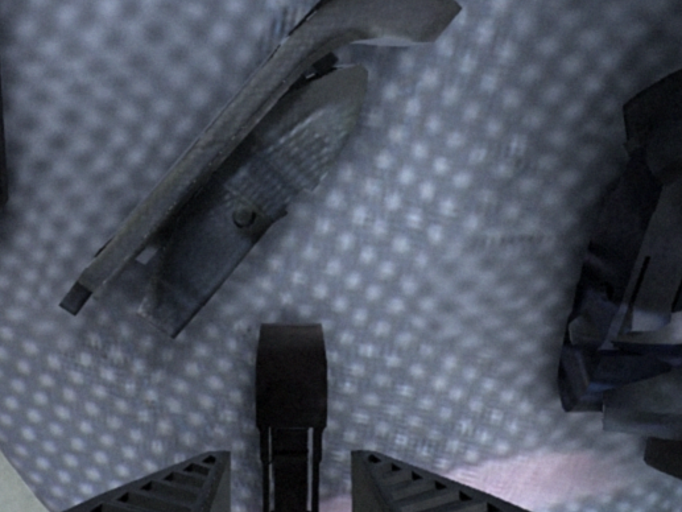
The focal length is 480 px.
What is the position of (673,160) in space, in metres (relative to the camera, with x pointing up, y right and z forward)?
(0.013, 0.046, 0.075)

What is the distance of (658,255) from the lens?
0.09m

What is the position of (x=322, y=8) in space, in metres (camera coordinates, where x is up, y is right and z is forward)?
(0.033, -0.003, 0.066)

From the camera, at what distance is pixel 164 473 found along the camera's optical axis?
0.07 metres

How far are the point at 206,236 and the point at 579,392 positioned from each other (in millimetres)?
76

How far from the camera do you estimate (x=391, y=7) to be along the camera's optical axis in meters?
0.07

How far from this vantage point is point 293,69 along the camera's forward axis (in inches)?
2.66

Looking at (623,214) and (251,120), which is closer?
(251,120)

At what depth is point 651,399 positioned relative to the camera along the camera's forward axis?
0.308 feet

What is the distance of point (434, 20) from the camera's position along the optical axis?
70 mm

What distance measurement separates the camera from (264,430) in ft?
0.30

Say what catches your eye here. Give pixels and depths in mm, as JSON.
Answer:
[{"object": "black plastic component", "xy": [281, 350], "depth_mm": 90}, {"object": "dark grey plastic component", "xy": [298, 122], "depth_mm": 71}, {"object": "dark plastic strip", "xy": [317, 33], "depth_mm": 67}]

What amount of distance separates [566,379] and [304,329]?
0.05 metres

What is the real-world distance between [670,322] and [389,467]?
54 mm

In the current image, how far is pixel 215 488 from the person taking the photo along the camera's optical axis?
7.0 cm
